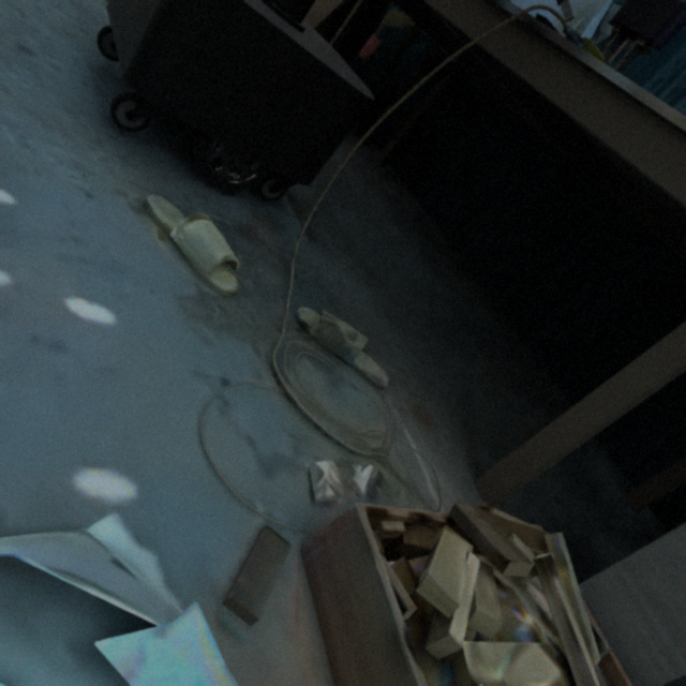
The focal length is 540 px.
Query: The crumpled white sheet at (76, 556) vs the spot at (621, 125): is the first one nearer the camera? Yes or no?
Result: yes
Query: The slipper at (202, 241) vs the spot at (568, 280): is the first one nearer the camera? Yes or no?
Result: yes
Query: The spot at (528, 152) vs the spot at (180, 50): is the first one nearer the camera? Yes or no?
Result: no
